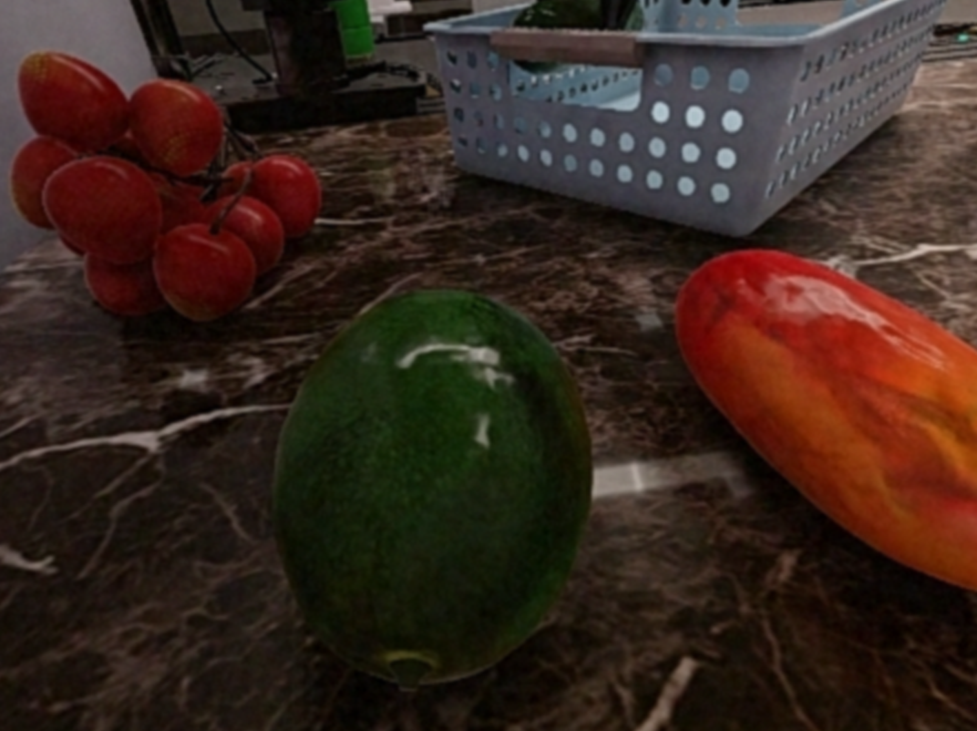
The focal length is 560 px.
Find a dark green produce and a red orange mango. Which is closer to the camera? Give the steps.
Dark green produce: at (386, 486), depth: about 8.4 cm
Red orange mango: at (831, 404), depth: about 12.0 cm
Depths: 8.4 < 12.0
Closer to the camera: dark green produce
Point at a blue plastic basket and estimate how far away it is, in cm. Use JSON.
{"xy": [772, 136], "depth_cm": 22.8}
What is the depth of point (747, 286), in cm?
14.8
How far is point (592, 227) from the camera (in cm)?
28.7
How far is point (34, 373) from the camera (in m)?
0.216
